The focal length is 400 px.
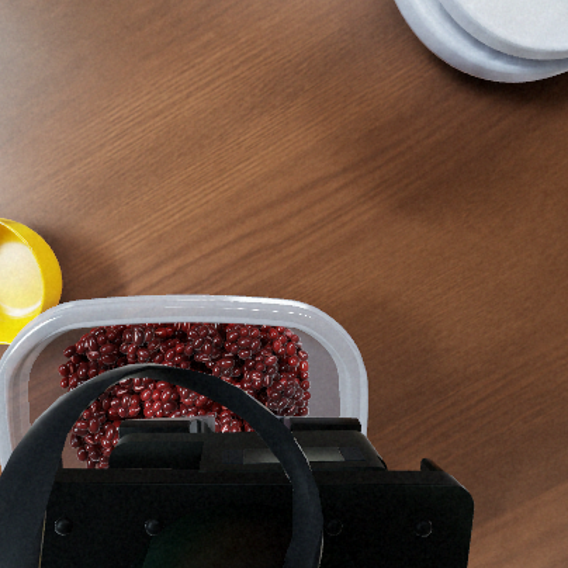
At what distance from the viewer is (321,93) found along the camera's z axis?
0.234 meters

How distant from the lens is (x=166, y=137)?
0.723 feet

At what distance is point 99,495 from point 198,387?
3.8cm

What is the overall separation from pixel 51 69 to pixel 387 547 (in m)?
0.253

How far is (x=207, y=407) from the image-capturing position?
22.0cm

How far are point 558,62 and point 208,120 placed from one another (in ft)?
0.573

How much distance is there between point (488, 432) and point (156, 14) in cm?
31.7

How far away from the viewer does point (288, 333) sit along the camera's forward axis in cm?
21.6

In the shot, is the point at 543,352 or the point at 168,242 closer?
the point at 168,242

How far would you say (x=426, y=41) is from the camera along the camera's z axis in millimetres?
226

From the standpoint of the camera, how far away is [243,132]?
22.8cm

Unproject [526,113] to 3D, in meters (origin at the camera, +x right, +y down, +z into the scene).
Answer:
(0.131, -0.092, 0.256)

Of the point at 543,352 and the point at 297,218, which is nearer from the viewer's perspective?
the point at 297,218

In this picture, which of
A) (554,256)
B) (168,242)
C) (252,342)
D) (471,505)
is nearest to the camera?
(471,505)

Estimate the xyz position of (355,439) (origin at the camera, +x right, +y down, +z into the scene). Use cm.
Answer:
(1.8, 4.2, 10.4)

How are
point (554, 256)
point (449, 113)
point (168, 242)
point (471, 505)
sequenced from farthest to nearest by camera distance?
point (554, 256)
point (449, 113)
point (168, 242)
point (471, 505)

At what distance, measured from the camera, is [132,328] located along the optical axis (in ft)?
0.618

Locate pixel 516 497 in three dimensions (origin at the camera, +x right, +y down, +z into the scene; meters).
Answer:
(0.160, 0.152, 0.285)

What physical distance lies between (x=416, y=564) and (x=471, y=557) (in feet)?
0.857

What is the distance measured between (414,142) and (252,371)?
15.7cm

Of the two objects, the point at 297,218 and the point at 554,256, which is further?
the point at 554,256

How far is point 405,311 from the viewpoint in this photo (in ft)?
0.838

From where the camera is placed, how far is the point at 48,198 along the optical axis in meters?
0.211
